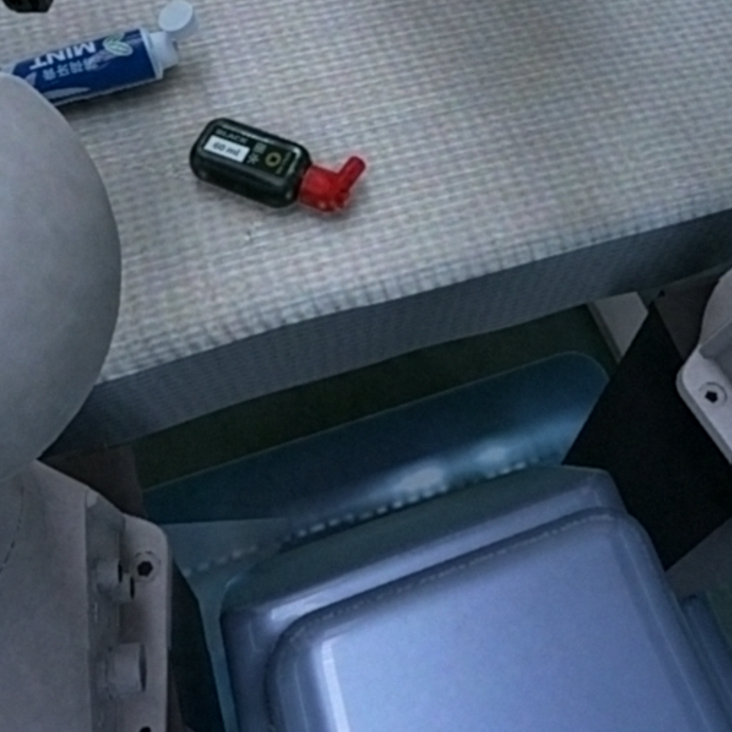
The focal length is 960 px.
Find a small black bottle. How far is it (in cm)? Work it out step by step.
Position in the image: (265, 183)
Edge pixels: (194, 141), (302, 182)
Size in pixels = sqrt((302 - 194)^2 + (182 - 141)^2) = 116 px
Actual size: about 7.7 cm
Distance from the camera = focal length * actual size / size in pixels = 960 * 7.7 / 116 = 63.7 cm
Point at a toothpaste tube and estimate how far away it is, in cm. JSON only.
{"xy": [88, 58], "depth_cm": 64.9}
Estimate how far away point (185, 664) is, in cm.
67.9
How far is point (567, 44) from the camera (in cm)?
74.0
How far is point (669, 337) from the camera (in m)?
0.605
